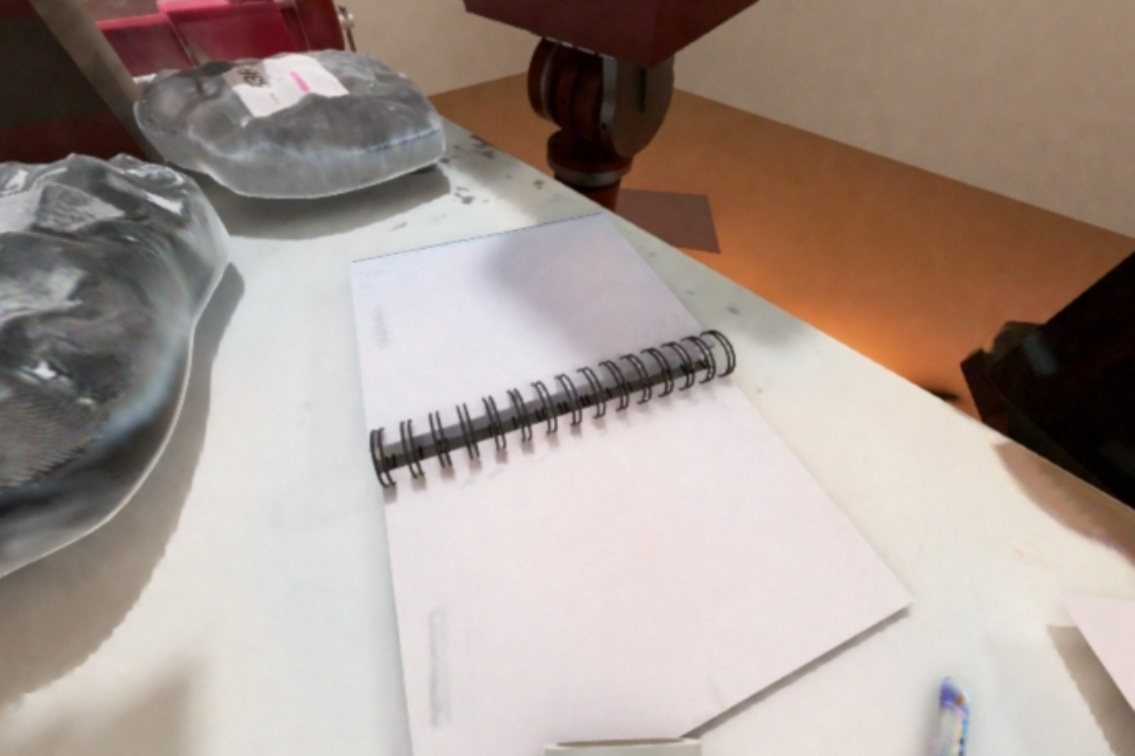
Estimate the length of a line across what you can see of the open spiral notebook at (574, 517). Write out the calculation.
Real size: about 19.5 cm
Opposite edges: (389, 553), (808, 472)
Size in the image = sqrt((808 - 389)^2 + (553 - 472)^2) = 427 px
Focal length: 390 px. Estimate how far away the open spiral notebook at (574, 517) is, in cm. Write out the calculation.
Depth = focal length * real size / size in the image = 390 * 19.5 / 427 = 17.8 cm
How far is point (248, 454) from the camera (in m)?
0.194
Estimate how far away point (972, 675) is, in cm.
14.4
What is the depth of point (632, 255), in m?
0.276
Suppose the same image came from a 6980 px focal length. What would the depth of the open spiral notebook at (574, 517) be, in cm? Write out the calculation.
Depth = focal length * real size / size in the image = 6980 * 19.5 / 427 = 318.8 cm
